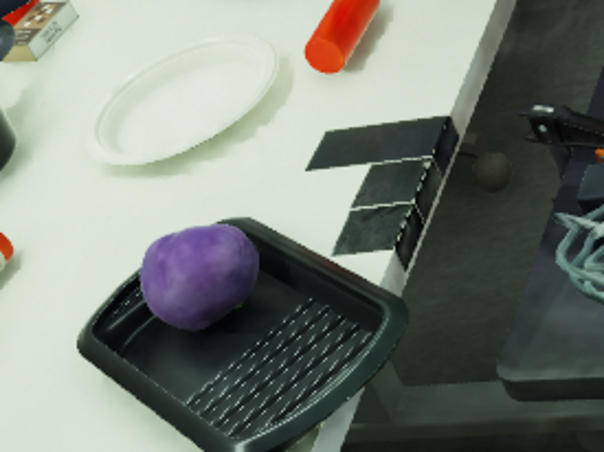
1. Tell me the distance from the camera to the spot at pixel (422, 80). In meters, please.
I'd estimate 1.24 m.
2. What's the depth to the black tray seen at (310, 332)? In meters, please.
Roughly 1.04 m from the viewpoint.
3. What distance is there between the white plate seen at (189, 75) and the black tray seen at (310, 332)? In meters, please.
Roughly 0.43 m in a straight line.
